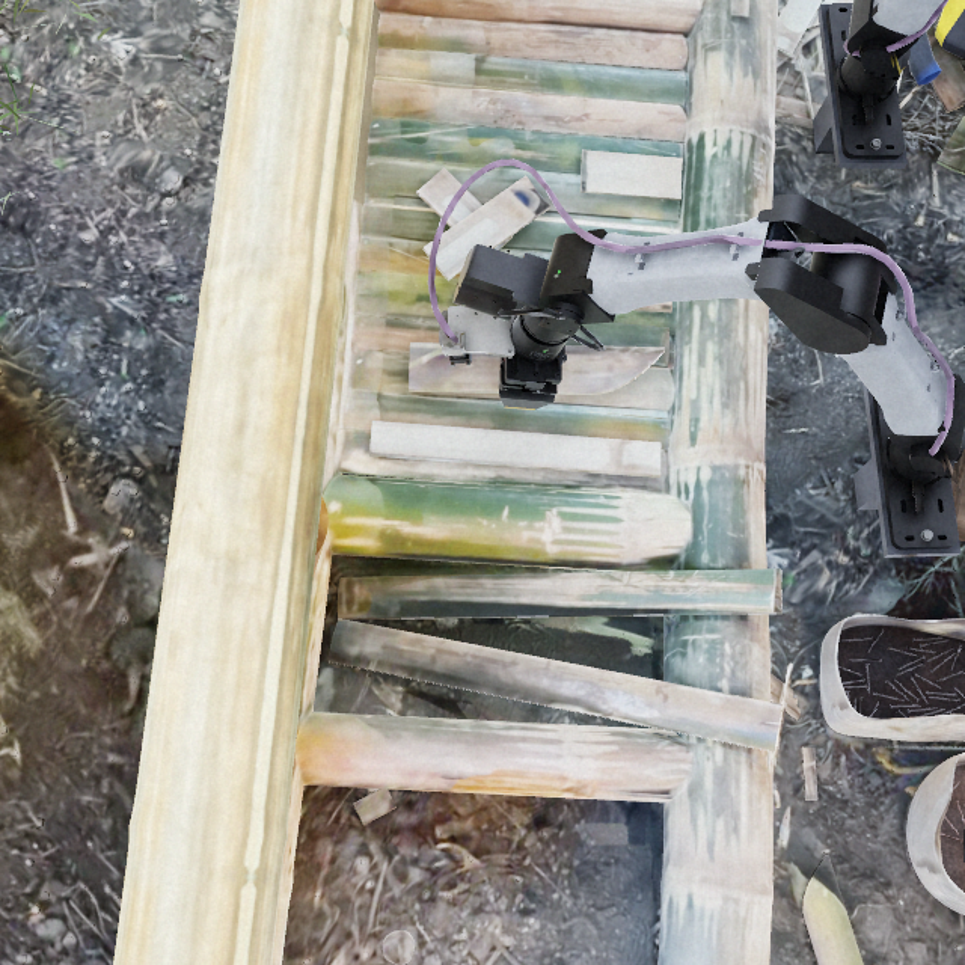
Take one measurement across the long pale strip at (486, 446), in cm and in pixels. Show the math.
Physical size: about 31.8 cm
Edge pixels: (371, 438), (660, 460)
Size in the image = sqrt((660 - 371)^2 + (460 - 438)^2) = 290 px
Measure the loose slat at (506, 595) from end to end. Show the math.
Physical size: about 48.3 cm
Edge pixels: (337, 599), (780, 591)
Size in the image = sqrt((780 - 337)^2 + (599 - 591)^2) = 443 px
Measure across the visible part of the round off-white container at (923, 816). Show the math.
Physical size: about 13.8 cm
Edge pixels: (935, 767), (935, 898)
Size in the image = 898 - 767 = 131 px
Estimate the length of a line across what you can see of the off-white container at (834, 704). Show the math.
Physical size: about 13.9 cm
Edge pixels: (892, 617), (892, 740)
Size in the image = 740 - 617 = 123 px
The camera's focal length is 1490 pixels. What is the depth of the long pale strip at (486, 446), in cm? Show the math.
Distance = focal length * physical size / size in the image = 1490 * 31.8 / 290 = 163.4 cm
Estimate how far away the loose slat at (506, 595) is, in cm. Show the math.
Distance = focal length * physical size / size in the image = 1490 * 48.3 / 443 = 162.5 cm
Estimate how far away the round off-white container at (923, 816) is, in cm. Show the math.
Distance = focal length * physical size / size in the image = 1490 * 13.8 / 131 = 157.0 cm
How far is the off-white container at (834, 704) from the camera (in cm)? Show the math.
Distance = focal length * physical size / size in the image = 1490 * 13.9 / 123 = 168.4 cm
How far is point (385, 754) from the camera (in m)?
1.527
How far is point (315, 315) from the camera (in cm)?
111.6
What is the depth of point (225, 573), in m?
1.047
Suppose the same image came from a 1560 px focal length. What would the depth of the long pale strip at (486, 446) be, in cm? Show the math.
Distance = focal length * physical size / size in the image = 1560 * 31.8 / 290 = 171.1 cm
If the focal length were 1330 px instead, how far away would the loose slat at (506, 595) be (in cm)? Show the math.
Distance = focal length * physical size / size in the image = 1330 * 48.3 / 443 = 145.0 cm
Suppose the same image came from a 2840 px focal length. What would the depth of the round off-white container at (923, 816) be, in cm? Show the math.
Distance = focal length * physical size / size in the image = 2840 * 13.8 / 131 = 299.2 cm
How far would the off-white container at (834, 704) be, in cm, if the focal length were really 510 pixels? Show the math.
Distance = focal length * physical size / size in the image = 510 * 13.9 / 123 = 57.6 cm
